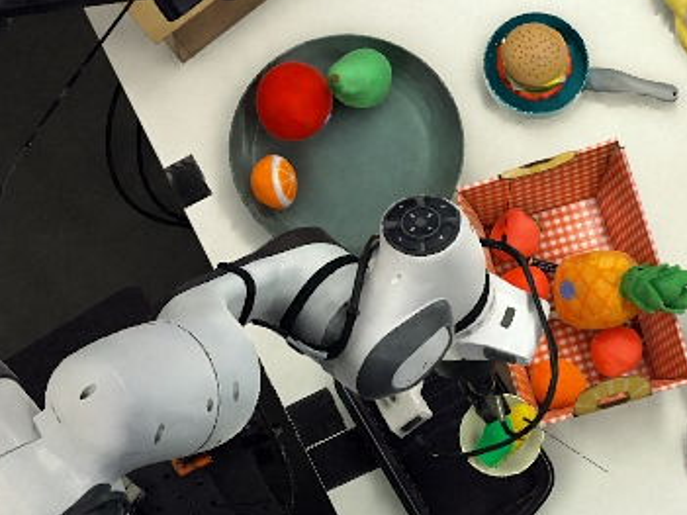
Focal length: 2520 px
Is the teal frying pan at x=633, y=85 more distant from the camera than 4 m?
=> nope
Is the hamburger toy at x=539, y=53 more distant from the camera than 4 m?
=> nope
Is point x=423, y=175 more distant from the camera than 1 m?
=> yep
